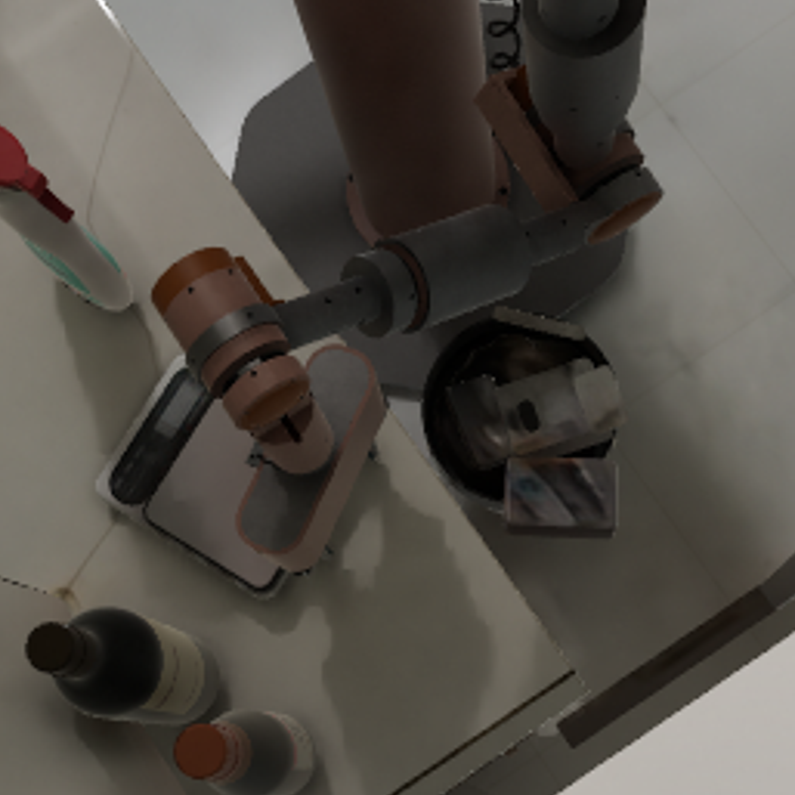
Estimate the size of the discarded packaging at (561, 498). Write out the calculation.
Physical size ≈ 12.3 cm
Edge pixels: (504, 498), (618, 498)
Apparent size = 618 - 504 = 114 px
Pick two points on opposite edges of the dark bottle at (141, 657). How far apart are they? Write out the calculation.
Physical size ≈ 6.7 cm
Edge pixels: (127, 720), (150, 619)
Apparent size = √((150 - 127)² + (720 - 619)²) = 104 px
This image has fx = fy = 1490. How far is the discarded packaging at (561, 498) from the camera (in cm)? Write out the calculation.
Distance = focal length × physical size / apparent size = 1490 × 12.3 / 114 = 160.8 cm
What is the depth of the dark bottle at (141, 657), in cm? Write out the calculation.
Distance = focal length × physical size / apparent size = 1490 × 6.7 / 104 = 96.0 cm
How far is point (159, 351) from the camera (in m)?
1.190
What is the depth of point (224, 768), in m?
0.893
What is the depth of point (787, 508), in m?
1.854
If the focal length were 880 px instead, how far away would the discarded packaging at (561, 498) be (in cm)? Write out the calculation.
Distance = focal length × physical size / apparent size = 880 × 12.3 / 114 = 94.9 cm
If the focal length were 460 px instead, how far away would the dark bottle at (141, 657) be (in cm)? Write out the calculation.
Distance = focal length × physical size / apparent size = 460 × 6.7 / 104 = 29.6 cm
